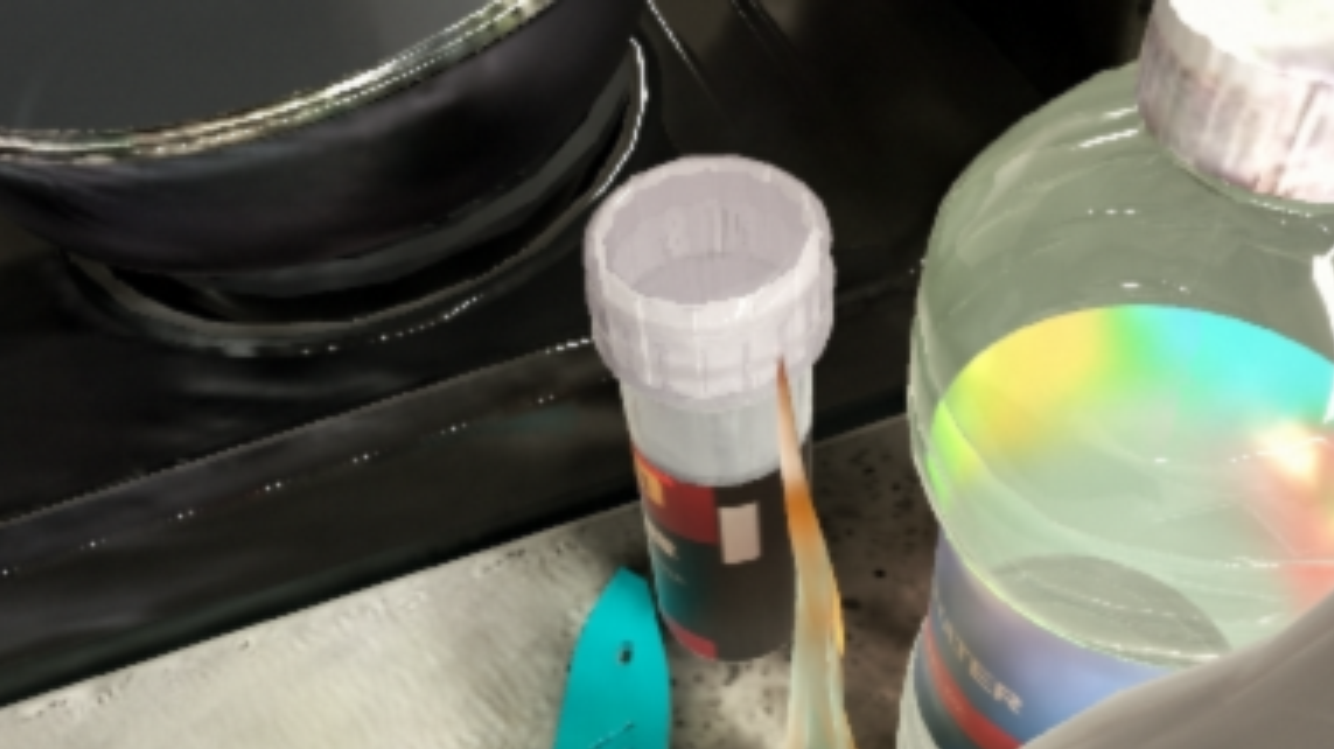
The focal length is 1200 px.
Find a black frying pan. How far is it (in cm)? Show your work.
Pixel: (516, 103)
Endpoints: (7, 220), (598, 97)
Size in pixels = sqrt((598 - 7)^2 + (220 - 97)^2) = 604 px
Physical size: about 17.6 cm
Distance from the camera = focal length * physical size / size in pixels = 1200 * 17.6 / 604 = 35.0 cm
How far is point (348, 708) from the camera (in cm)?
34.4
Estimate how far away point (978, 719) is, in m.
0.240
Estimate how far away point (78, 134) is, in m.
0.307
